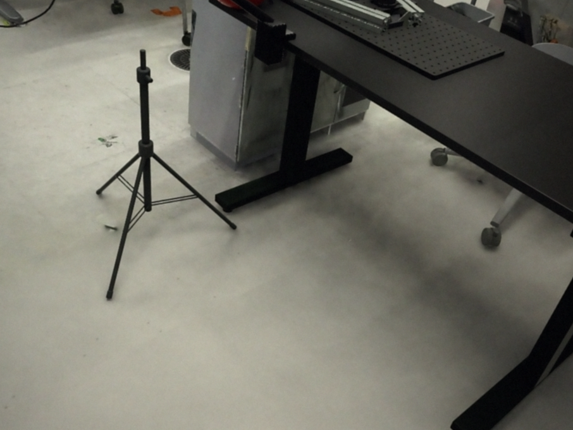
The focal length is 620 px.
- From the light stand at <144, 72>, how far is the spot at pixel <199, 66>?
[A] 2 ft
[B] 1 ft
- A
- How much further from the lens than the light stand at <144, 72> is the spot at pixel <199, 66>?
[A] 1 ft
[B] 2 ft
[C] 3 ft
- B
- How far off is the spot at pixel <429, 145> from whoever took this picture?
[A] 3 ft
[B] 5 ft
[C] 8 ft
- C
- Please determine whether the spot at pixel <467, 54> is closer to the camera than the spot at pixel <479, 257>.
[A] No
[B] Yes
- B
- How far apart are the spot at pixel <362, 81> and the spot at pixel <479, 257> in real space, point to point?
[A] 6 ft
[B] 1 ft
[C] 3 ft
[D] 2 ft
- C
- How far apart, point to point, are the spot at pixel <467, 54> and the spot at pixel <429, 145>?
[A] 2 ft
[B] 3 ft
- B
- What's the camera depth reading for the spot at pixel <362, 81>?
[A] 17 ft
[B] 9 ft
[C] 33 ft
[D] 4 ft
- D
